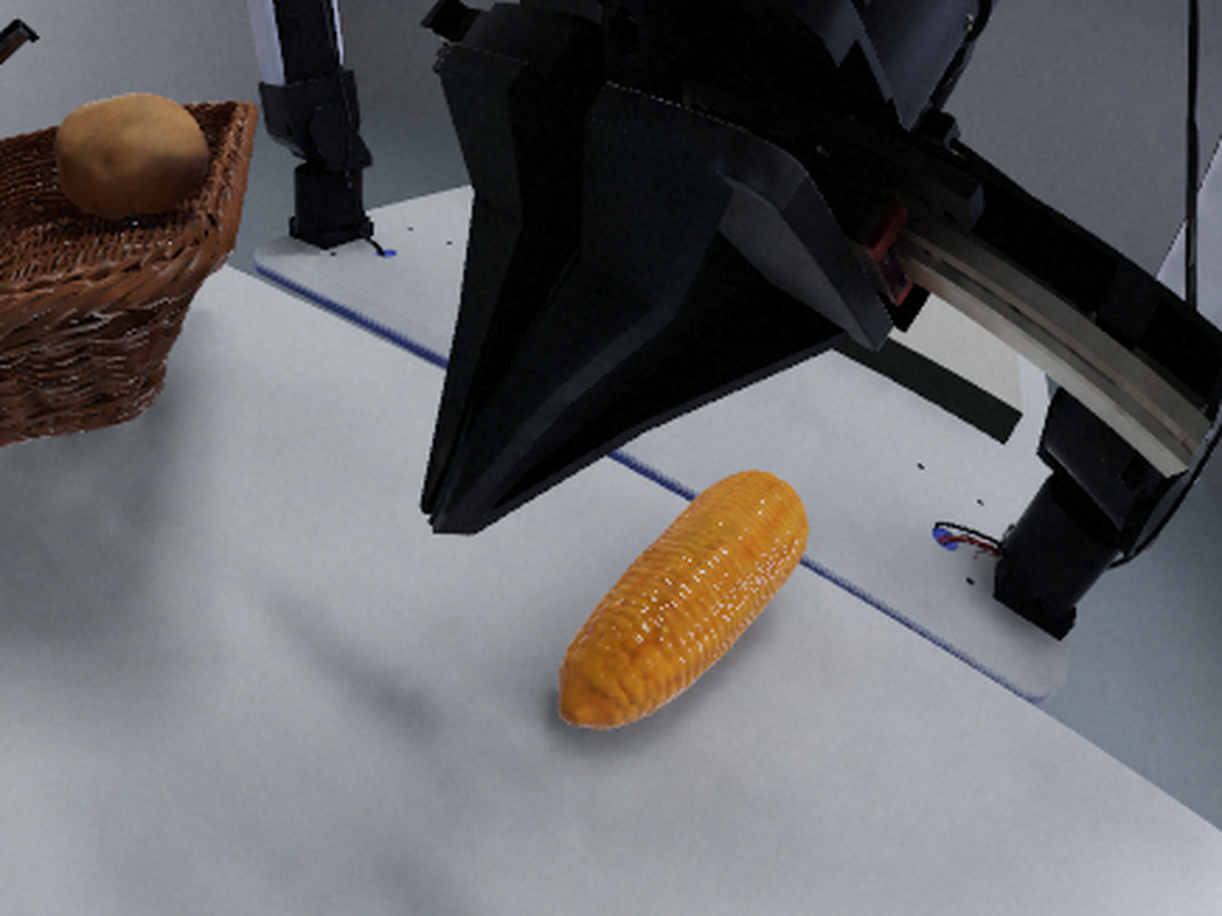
> Does the orange corn cob seen at (686, 574) measure less than 1 inch from side to side? Write 1 for yes and 0 for no.
0
> How far from the orange corn cob seen at (686, 574) is the brown potato seen at (150, 130)?
12 inches.
> Which has the larger distance to the camera, the brown potato seen at (150, 130) or the orange corn cob seen at (686, 574)?
The brown potato.
